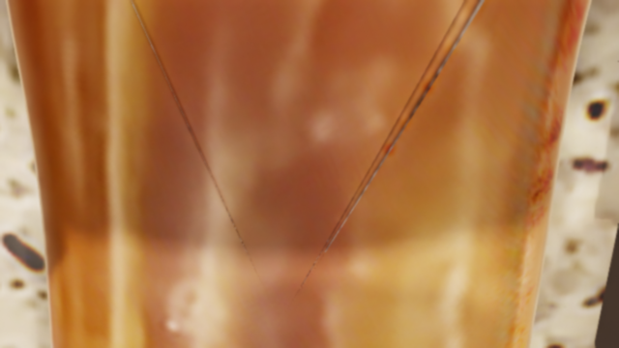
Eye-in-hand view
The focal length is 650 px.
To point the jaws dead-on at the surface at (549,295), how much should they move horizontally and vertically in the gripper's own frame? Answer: Move the gripper 3.9 cm right and 1.7 cm down.
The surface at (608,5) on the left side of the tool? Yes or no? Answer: No.
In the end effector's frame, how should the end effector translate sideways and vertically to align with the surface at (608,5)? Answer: Aligning the claw with the surface at (608,5) in the tool frame takes 4.1 cm right and 2.7 cm up.
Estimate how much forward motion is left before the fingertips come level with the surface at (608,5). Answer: Approximately 2.2 cm.
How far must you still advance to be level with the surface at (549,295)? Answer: 2.1 cm from the fingertips.
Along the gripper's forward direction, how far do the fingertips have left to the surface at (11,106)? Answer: It's 2.1 cm.
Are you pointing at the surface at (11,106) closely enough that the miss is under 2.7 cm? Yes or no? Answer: No.
